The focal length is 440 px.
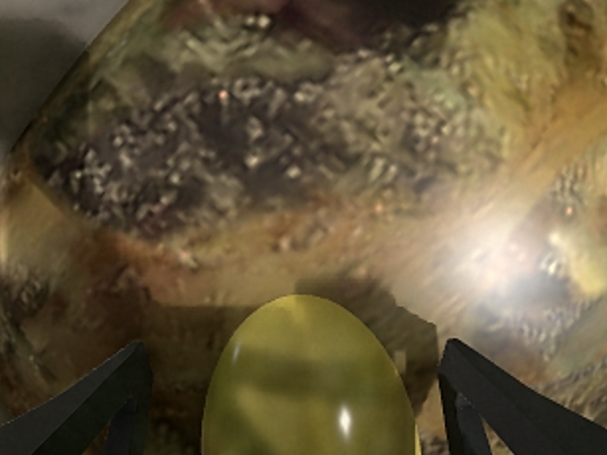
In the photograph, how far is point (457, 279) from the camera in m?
0.116

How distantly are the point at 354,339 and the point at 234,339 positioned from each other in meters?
0.033

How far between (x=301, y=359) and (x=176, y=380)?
3.8cm

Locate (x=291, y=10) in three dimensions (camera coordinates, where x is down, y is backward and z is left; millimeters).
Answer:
(-58, -109, 3)

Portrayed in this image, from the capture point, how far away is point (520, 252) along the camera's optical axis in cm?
11.5

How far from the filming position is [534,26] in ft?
0.357

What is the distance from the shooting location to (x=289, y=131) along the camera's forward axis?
112 mm

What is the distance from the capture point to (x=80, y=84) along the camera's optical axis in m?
0.110

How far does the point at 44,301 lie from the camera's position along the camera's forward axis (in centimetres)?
11.6

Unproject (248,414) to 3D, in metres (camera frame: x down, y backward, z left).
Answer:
(0.050, -0.111, 0.015)

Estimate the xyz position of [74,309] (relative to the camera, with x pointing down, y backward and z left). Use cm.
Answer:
(2.3, -11.6, 6.7)

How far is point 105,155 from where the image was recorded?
112 mm

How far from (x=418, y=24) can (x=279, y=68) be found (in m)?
0.039

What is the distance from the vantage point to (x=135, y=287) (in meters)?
0.116

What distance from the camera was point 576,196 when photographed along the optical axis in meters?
0.113

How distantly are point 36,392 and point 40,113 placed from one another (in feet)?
0.290

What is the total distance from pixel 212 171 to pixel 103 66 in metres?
0.044

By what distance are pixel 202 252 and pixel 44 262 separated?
5.0 cm
